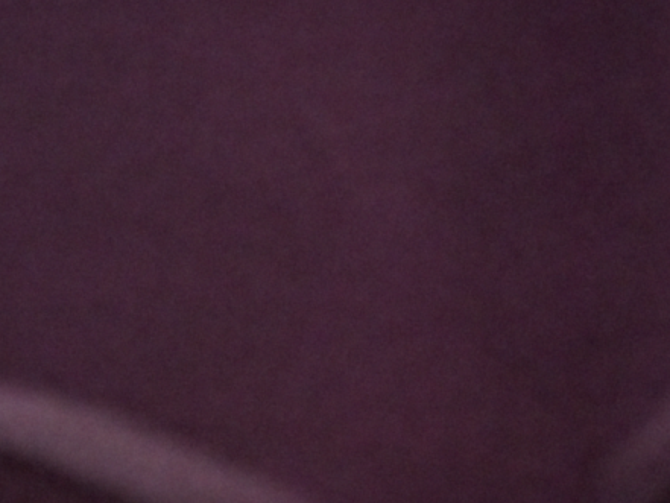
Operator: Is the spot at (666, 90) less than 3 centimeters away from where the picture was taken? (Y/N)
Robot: N.
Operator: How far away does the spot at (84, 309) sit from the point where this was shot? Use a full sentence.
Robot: The estimated depth of the spot at (84, 309) from the camera is 8.0 centimeters.
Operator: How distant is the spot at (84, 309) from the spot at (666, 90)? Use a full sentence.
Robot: The spot at (666, 90) and the spot at (84, 309) are 2.7 centimeters apart.
